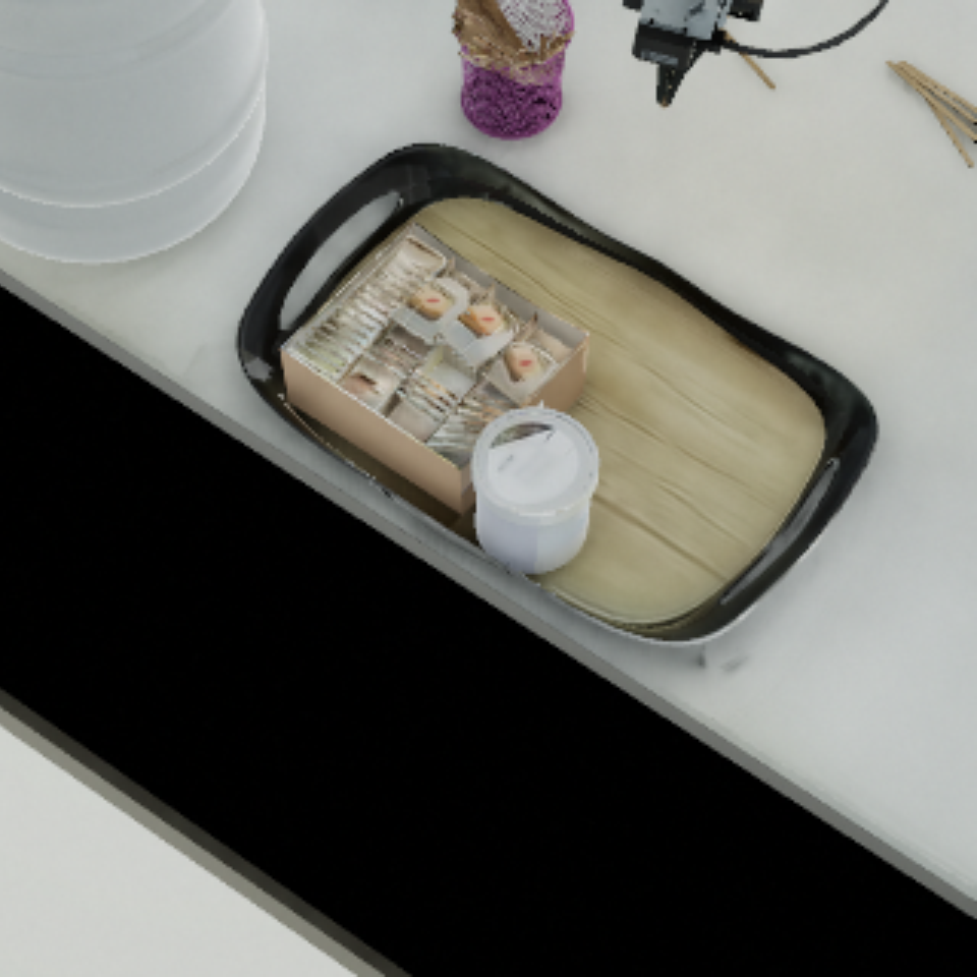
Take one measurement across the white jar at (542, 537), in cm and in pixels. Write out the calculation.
Physical size ≈ 7.7 cm
Edges: (476, 532), (582, 541)
Apparent size = √((582 − 476)² + (541 − 532)²) = 106 px
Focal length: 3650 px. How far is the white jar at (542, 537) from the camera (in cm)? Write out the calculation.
Distance from the camera = focal length × physical size ÷ apparent size = 3650 × 7.7 ÷ 106 = 265.1 cm
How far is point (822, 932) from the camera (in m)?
2.744
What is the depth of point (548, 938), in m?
3.130
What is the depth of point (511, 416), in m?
2.608
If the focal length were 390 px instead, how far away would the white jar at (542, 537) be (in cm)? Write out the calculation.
Distance from the camera = focal length × physical size ÷ apparent size = 390 × 7.7 ÷ 106 = 28.3 cm
